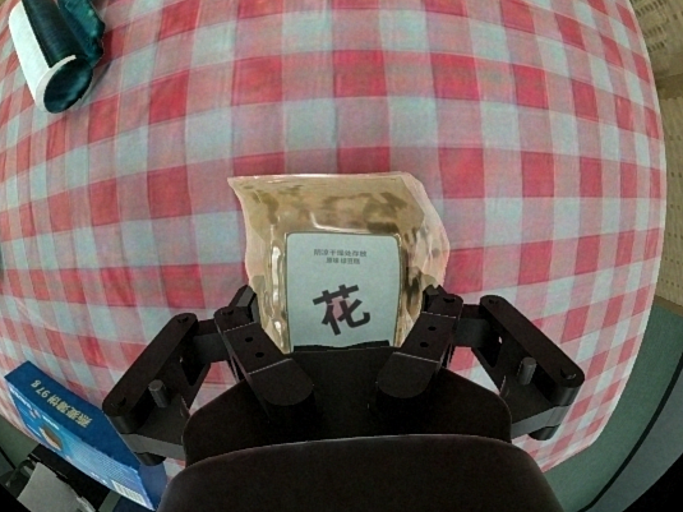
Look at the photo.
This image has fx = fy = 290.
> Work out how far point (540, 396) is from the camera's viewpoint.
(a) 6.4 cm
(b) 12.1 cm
a
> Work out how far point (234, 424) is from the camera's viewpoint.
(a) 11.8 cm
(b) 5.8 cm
b
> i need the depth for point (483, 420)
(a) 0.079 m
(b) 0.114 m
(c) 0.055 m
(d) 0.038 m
c
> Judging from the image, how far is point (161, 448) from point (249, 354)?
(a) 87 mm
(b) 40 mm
b
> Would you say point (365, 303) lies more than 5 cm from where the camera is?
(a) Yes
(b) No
a
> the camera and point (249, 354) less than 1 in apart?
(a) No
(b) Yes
a
